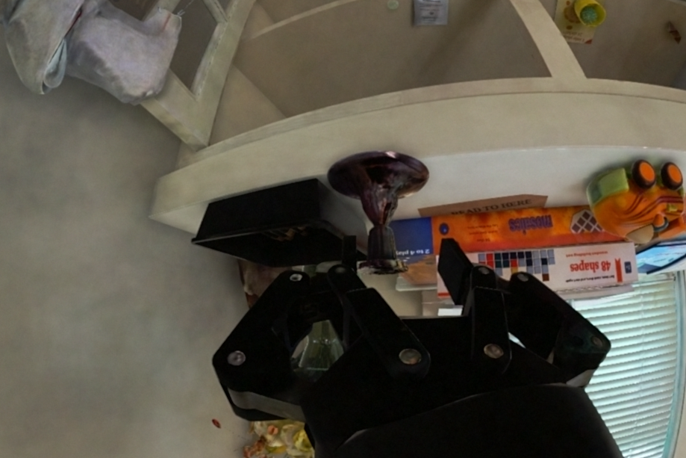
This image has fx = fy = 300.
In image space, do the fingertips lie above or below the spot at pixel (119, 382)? above
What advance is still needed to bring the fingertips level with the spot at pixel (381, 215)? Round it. 0.09m
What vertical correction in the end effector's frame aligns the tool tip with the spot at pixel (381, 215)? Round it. down by 0.01m
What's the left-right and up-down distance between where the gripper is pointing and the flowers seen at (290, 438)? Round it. left by 0.13m, then down by 0.40m
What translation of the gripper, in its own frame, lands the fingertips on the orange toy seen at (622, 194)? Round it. right by 0.22m, then up by 0.04m, then forward by 0.04m
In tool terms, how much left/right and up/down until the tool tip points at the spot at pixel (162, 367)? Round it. left by 0.30m, then down by 0.23m
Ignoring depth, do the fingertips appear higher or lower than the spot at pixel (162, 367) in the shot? higher
